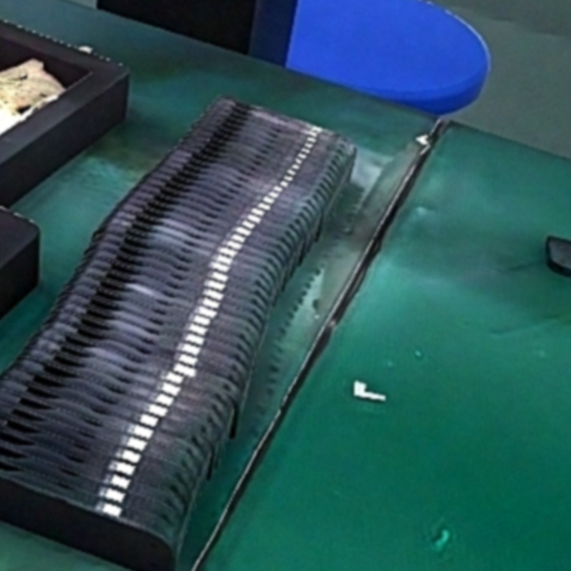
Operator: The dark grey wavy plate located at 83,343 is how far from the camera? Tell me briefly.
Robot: 13.3 in or so.
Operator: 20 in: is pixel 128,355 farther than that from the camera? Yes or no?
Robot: no
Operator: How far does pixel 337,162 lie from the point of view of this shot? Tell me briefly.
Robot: About 17.8 in.
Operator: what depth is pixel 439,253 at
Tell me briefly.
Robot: 17.6 in.
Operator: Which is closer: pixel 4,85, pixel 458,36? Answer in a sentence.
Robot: Pixel 4,85 is in front.
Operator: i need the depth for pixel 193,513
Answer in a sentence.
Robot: It's 12.6 in away.
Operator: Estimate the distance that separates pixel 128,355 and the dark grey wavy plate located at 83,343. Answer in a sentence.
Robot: It comes to 0.6 in.
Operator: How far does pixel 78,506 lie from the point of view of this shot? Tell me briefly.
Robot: Roughly 11.3 in.
